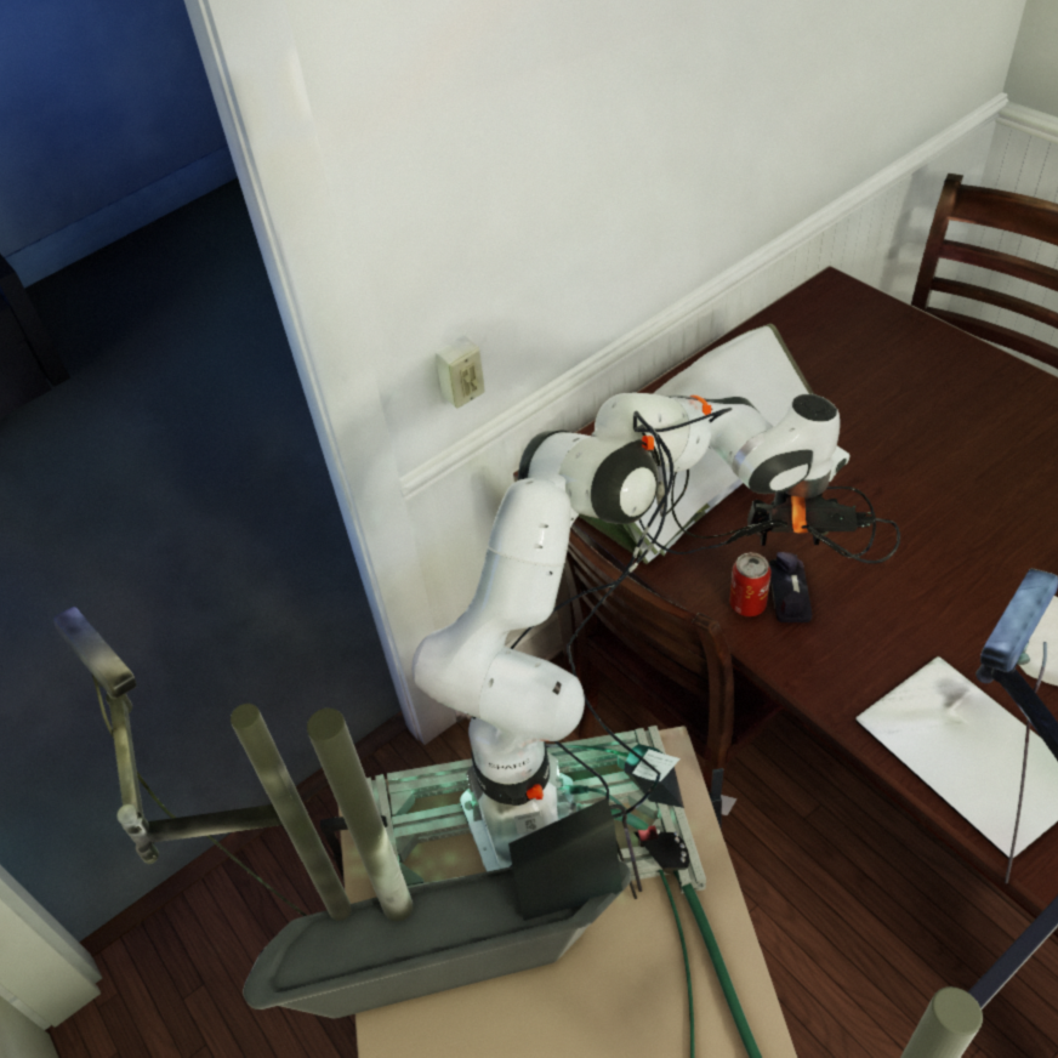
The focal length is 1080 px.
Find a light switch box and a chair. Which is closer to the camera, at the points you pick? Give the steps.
Light switch box: pixel (455, 367), depth ≈ 200.6 cm
Chair: pixel (1031, 223), depth ≈ 240.7 cm
Compare the depths: 200.6 < 240.7
Closer: light switch box
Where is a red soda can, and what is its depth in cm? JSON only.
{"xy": [748, 603], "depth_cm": 196.6}
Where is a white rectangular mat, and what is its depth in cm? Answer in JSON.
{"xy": [971, 780], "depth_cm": 172.3}
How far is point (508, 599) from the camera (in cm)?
148.2
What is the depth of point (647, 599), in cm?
186.4
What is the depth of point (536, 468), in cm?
155.3
